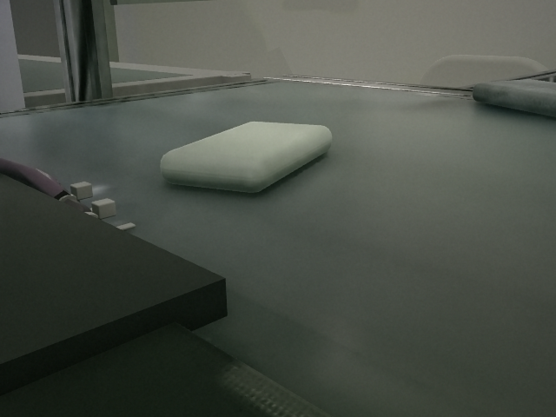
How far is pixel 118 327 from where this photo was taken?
0.122 meters

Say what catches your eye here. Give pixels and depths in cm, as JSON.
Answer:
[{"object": "rounded rectangular case", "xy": [227, 158], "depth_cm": 23.4}, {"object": "grey rounded bar", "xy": [519, 89], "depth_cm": 40.7}]

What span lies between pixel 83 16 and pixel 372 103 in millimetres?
246

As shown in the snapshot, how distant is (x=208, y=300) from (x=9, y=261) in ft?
0.176

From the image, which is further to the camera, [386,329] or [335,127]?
[335,127]

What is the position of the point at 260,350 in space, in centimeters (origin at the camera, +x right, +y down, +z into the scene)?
(-0.4, 3.0, 12.7)

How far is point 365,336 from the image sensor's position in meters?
0.131

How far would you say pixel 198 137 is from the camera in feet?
1.140

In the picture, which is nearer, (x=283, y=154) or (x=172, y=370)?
(x=172, y=370)

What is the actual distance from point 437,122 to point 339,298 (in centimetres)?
25.3

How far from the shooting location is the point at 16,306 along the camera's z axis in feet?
0.418

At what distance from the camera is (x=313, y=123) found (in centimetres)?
38.2

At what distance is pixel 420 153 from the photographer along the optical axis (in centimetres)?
29.7

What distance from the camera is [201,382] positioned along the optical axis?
0.110m

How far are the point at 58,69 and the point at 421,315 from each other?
2.578ft

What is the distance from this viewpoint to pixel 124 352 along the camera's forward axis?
0.120m

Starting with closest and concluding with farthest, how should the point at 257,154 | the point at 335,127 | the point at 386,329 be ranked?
1. the point at 386,329
2. the point at 257,154
3. the point at 335,127

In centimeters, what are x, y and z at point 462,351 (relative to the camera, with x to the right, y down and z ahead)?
(3.8, 2.9, 12.5)
